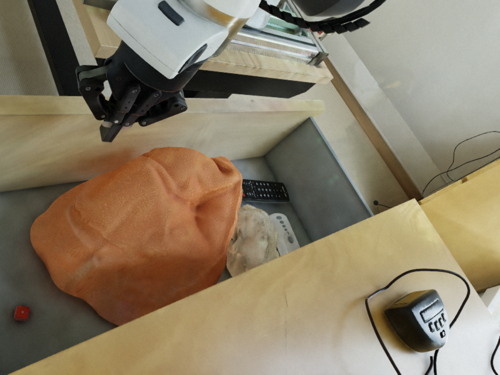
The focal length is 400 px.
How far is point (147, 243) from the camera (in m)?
0.510
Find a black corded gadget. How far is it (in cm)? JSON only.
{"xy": [429, 329], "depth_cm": 51.1}
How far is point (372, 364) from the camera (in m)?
0.473
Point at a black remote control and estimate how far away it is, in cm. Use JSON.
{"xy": [272, 190], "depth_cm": 88.0}
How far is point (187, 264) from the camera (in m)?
0.530
